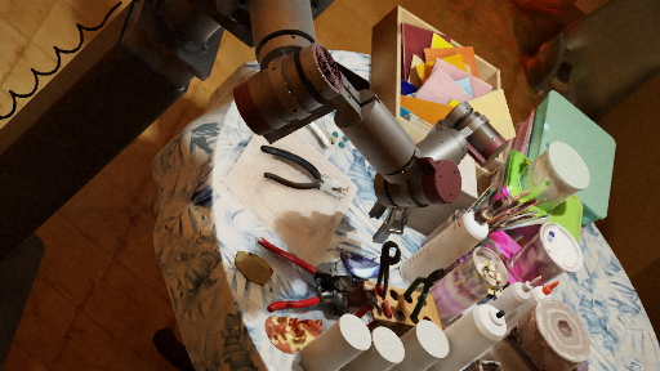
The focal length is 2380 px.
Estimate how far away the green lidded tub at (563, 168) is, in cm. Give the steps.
Physical span: about 10.0 cm
Edges: (536, 158), (571, 195)
Span in the image = sqrt((571 - 536)^2 + (195 - 158)^2) = 51 px
Distance from the camera = focal length * physical span / span in the image = 2380 * 10.0 / 51 = 466.7 cm
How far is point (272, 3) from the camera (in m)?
3.93
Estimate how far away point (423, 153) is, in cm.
408.4
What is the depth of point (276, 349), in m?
4.20
